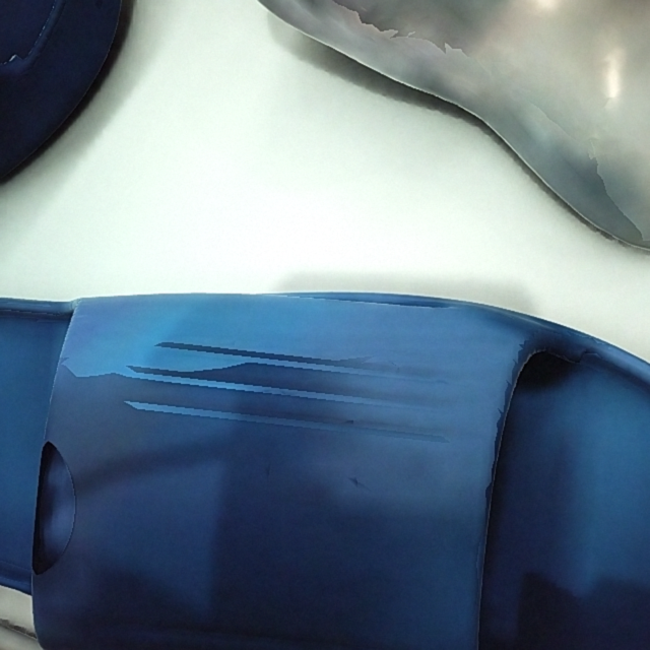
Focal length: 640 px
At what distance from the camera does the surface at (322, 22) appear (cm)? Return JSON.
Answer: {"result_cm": 16.5}
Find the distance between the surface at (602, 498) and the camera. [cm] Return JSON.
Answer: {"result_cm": 14.7}
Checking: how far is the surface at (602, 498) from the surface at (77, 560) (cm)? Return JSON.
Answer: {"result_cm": 11.2}
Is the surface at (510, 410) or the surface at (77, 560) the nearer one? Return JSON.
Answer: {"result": "surface at (77, 560)"}
